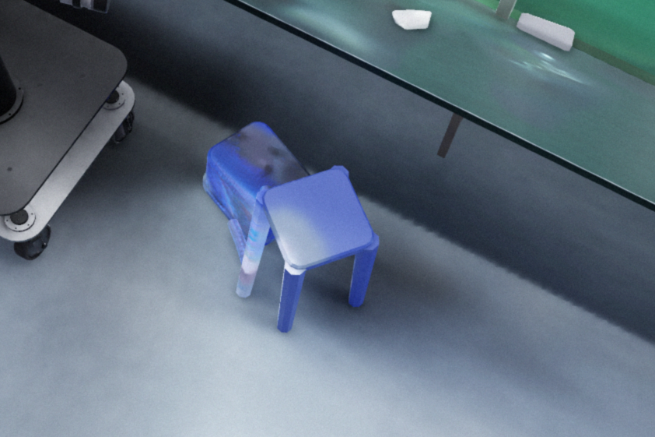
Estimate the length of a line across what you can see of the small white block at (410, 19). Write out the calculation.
Physical span ~ 9.2 cm
Edge pixels: (394, 19), (430, 19)
Span in pixels = 430 - 394 = 36 px
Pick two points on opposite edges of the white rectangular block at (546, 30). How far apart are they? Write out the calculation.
Physical span ~ 15.2 cm
Edge pixels: (519, 17), (572, 42)
Span in pixels = sqrt((572 - 519)**2 + (42 - 17)**2) = 59 px
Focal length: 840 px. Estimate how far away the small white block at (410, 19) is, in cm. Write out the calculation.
Depth = focal length * physical span / span in pixels = 840 * 9.2 / 36 = 214.7 cm
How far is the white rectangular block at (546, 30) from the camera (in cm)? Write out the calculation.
Depth = focal length * physical span / span in pixels = 840 * 15.2 / 59 = 216.4 cm
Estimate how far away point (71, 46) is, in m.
2.499
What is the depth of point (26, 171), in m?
2.342
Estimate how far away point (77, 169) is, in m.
2.550
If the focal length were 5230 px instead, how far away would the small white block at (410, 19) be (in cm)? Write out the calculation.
Depth = focal length * physical span / span in pixels = 5230 * 9.2 / 36 = 1336.6 cm
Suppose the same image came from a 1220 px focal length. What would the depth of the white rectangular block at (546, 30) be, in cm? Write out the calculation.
Depth = focal length * physical span / span in pixels = 1220 * 15.2 / 59 = 314.3 cm
